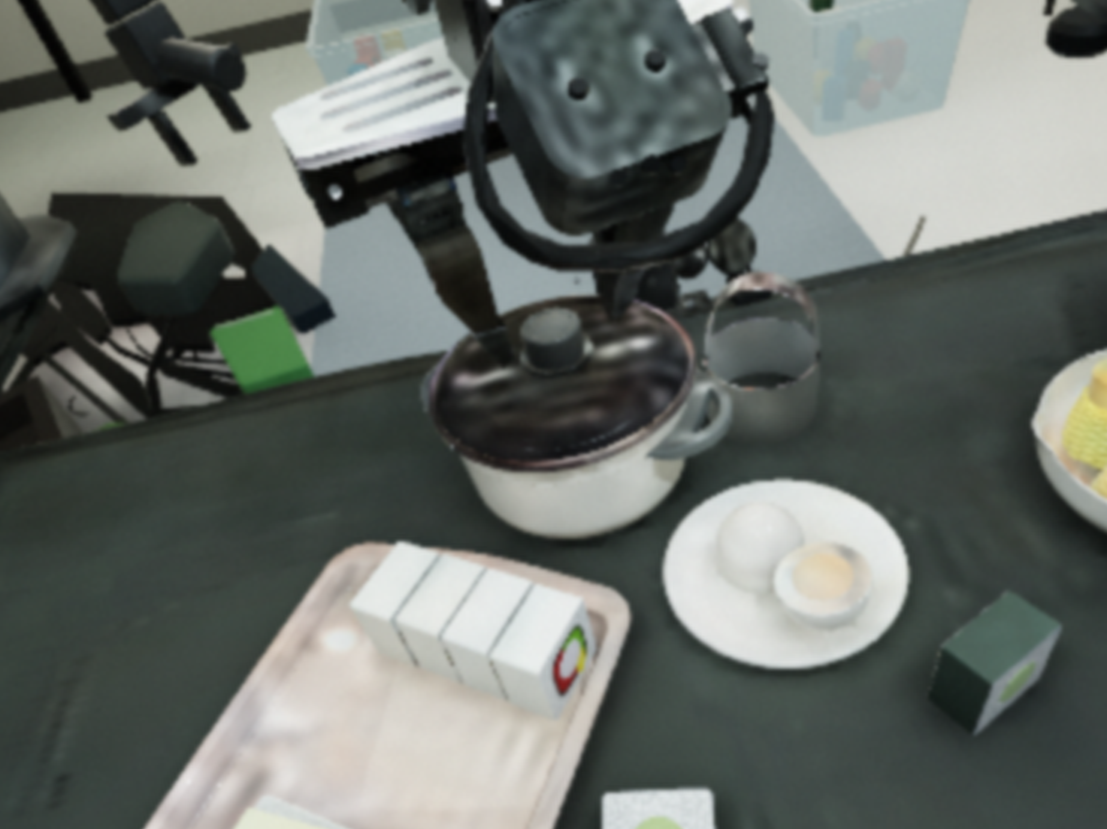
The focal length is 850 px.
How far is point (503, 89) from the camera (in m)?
0.203
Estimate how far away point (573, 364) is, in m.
0.365
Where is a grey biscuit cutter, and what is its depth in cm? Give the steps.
Pixel: (772, 425)
Edges: (762, 273), (762, 443)
Apparent size = 443 - 273 = 170 px
True size ~ 8.1 cm
Depth = focal length * true size / apparent size = 850 * 8.1 / 170 = 40.5 cm
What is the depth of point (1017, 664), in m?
0.282
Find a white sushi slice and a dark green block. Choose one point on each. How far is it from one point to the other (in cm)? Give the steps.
White sushi slice: pixel (455, 582), depth ~ 33.9 cm
Dark green block: pixel (984, 688), depth ~ 28.3 cm
Offset across the image ~ 18.9 cm
Depth offset = 33.9 - 28.3 = 5.6 cm
Straight-line distance = sqrt(offset across the image**2 + depth offset**2) = sqrt(18.9**2 + 5.6**2) = 19.7 cm
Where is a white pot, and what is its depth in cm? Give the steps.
Pixel: (630, 473)
Edges: (493, 508), (731, 423)
Apparent size = sqrt((731 - 493)**2 + (508 - 423)**2) = 253 px
True size ~ 11.3 cm
Depth = focal length * true size / apparent size = 850 * 11.3 / 253 = 38.0 cm
